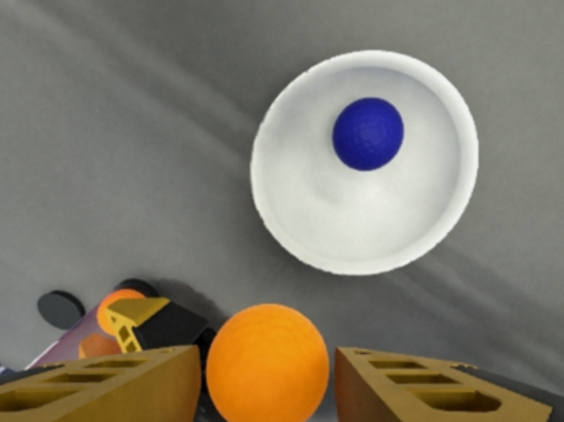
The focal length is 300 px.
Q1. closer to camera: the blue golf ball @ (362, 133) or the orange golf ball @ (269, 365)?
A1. orange golf ball

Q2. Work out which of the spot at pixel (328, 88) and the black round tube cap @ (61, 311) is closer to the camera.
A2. spot at pixel (328, 88)

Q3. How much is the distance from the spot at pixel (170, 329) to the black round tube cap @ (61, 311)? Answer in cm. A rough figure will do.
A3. 14

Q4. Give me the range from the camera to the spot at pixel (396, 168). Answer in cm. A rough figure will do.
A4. 19

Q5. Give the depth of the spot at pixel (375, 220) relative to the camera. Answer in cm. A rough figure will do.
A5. 20

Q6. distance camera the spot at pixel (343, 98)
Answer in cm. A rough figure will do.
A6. 18

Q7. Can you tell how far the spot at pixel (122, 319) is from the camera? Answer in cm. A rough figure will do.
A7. 20

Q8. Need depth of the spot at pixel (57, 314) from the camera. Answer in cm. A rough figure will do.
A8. 28

